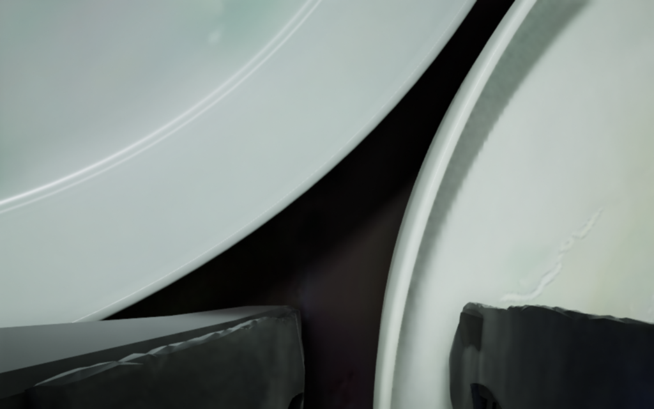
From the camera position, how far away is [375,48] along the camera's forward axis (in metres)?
0.074

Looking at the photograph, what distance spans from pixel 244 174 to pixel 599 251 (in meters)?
0.070

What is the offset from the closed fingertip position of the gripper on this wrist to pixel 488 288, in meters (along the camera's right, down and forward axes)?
(0.020, -0.007, 0.012)

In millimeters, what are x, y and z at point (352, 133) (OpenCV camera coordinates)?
(3, -8, 68)

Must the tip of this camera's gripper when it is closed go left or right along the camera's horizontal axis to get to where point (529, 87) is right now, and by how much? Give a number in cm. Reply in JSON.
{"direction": "right", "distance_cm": 2.6}

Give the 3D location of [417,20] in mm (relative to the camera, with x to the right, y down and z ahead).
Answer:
(11, -22, 72)

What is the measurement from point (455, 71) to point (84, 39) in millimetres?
56

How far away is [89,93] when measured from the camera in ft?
0.240

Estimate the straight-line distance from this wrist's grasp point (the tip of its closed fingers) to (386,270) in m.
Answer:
0.014

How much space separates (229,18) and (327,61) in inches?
0.56

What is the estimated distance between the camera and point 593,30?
0.099m

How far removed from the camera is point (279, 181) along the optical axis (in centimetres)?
6.8

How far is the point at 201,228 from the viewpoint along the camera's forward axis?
0.066m

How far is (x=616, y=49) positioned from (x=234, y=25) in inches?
2.57

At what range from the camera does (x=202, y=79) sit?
7.8 cm

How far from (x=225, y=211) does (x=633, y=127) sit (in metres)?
0.077

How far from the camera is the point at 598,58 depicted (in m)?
0.100

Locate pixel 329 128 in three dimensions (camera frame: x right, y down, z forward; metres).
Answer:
(0.000, -0.009, 0.070)

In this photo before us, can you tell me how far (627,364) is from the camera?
0.037 metres

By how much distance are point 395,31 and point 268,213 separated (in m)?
0.028

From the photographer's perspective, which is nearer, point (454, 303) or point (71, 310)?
point (71, 310)

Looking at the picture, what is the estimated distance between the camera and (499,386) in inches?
2.47

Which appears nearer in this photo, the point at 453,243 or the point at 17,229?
the point at 17,229

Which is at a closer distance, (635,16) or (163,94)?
(163,94)

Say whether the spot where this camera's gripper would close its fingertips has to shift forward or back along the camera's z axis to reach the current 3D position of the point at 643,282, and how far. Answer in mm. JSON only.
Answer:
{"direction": "forward", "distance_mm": 22}
